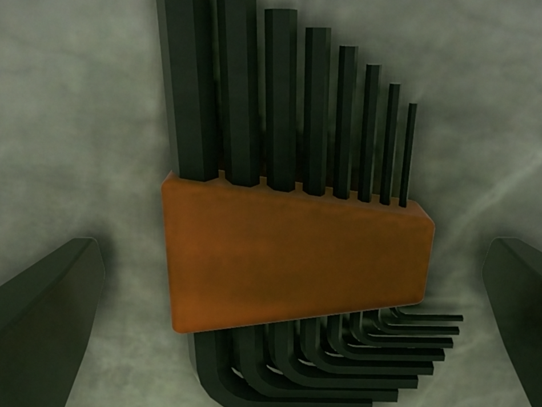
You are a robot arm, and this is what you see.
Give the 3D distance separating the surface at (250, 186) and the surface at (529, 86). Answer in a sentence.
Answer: The surface at (250, 186) and the surface at (529, 86) are 0.055 m apart.
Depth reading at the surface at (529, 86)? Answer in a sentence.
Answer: The scene depth at the surface at (529, 86) is 0.082 m.
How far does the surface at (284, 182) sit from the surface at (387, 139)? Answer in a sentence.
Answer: The 3D distance between the surface at (387, 139) and the surface at (284, 182) comes to 0.020 m.
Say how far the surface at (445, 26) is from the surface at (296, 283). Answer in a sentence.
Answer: The distance of the surface at (445, 26) from the surface at (296, 283) is about 0.054 m.
